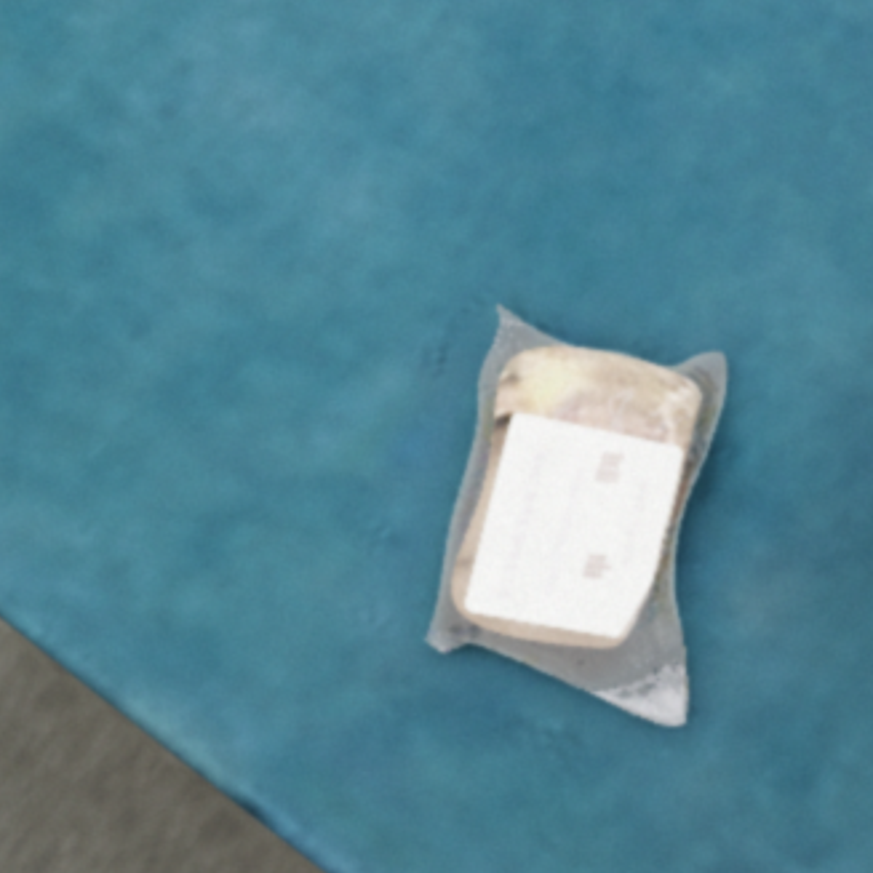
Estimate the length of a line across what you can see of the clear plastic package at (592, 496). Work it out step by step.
Actual span ≈ 12.9 cm
Opposite edges: (555, 677), (622, 352)
Span in the image = √((622 - 555)² + (677 - 352)²) = 332 px
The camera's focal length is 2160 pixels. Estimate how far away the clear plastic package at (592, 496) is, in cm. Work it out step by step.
Distance = focal length × actual span / span in the image = 2160 × 12.9 / 332 = 83.9 cm
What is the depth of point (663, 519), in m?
0.830
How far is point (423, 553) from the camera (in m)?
0.871
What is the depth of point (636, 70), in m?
0.895
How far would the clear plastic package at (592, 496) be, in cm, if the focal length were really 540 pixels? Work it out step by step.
Distance = focal length × actual span / span in the image = 540 × 12.9 / 332 = 21.0 cm
